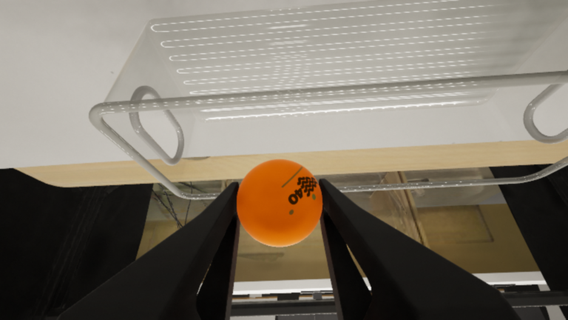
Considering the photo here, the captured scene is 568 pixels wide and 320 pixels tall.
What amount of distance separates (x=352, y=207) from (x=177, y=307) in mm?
58

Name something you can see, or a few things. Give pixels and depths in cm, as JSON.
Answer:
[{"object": "orange ping pong ball", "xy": [284, 212], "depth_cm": 9.2}]

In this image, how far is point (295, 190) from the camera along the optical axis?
0.309 feet

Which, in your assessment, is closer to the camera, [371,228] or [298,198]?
[371,228]

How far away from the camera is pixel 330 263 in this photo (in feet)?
0.325

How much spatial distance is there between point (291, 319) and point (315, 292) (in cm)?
24.5

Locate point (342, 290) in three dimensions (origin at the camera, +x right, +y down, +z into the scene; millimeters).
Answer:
(23, 50, 90)

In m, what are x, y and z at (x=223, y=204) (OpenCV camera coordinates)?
(-0.022, 0.016, 0.086)

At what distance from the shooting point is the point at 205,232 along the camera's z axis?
68 mm

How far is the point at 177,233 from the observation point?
6.7 centimetres

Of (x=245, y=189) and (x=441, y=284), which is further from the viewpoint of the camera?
(x=245, y=189)

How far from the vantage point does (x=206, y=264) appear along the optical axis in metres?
0.065

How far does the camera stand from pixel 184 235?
6.6cm

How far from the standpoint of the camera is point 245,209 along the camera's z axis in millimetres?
97

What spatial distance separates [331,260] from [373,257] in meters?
0.043

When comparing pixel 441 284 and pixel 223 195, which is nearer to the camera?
pixel 441 284

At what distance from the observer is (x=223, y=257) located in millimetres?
96

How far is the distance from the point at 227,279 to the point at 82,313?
5.5 centimetres
